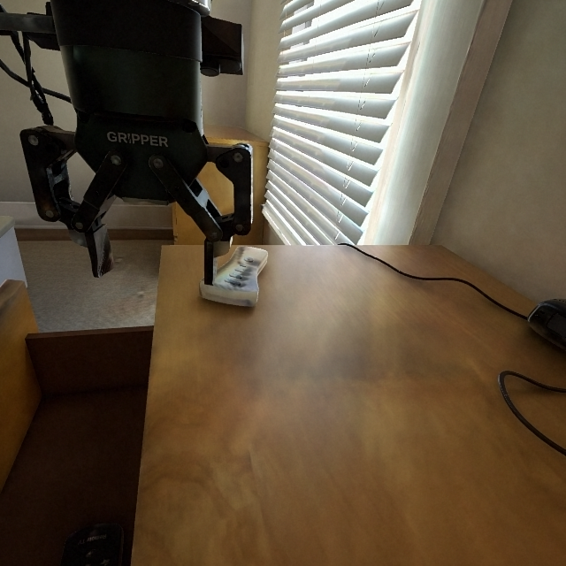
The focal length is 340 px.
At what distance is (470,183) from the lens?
573 millimetres

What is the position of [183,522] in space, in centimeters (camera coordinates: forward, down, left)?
(17.9, 12.6, 5.3)

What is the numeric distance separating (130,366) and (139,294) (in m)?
1.329

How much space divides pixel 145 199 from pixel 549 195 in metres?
0.505

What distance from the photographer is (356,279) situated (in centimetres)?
45.1

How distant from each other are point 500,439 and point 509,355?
122 mm

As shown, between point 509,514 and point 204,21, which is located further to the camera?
point 204,21

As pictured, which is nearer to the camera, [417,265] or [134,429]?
[134,429]

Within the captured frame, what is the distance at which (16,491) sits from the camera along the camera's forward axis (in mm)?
382

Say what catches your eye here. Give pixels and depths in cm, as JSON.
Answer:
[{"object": "black cable", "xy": [537, 433], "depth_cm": 22.5}, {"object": "white controller", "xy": [234, 279], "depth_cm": 37.0}]

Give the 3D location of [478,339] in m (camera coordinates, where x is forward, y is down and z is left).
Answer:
(0.360, 0.060, -0.208)

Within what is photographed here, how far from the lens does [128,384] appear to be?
52.6 cm

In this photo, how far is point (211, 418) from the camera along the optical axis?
23.7 cm

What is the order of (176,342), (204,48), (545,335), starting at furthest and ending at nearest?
(545,335) → (176,342) → (204,48)

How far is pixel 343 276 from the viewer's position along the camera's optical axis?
456 mm

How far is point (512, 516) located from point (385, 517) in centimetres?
7.9

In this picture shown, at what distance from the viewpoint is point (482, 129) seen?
0.547 metres

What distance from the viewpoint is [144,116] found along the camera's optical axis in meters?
0.185
